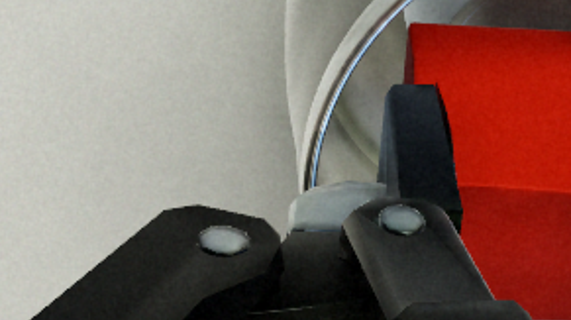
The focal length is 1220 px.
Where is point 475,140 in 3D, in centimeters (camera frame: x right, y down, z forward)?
(2.5, -0.3, 16.1)

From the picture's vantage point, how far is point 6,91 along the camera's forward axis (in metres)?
0.28

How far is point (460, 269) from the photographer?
0.12 m

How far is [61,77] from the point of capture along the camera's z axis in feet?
0.91

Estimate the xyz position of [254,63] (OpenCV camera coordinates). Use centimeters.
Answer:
(-0.7, -2.2, 27.4)

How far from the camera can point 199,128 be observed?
281mm

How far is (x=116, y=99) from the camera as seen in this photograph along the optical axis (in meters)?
0.28

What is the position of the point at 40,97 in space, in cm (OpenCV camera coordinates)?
(-5.6, -1.4, 27.9)

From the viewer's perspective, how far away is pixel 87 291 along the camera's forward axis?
11.0 cm

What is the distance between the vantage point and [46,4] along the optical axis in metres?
0.27

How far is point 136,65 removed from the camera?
27.5cm

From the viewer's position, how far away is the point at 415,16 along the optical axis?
224 mm

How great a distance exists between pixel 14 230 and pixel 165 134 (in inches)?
1.78
